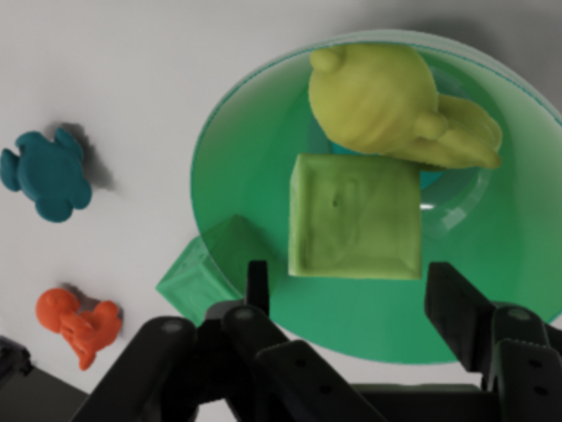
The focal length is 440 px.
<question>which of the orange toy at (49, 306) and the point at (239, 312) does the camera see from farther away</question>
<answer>I'd go with the orange toy at (49, 306).</answer>
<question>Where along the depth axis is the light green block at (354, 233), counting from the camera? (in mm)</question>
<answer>Roughly 191 mm from the viewpoint.</answer>
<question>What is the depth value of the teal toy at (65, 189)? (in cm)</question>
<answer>I'd estimate 29.3 cm.</answer>
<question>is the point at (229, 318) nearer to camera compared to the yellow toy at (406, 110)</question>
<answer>Yep.</answer>
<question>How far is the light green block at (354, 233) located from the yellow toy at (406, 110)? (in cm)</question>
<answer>6.2 cm</answer>
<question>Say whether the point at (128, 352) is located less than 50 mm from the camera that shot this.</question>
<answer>Nope.</answer>
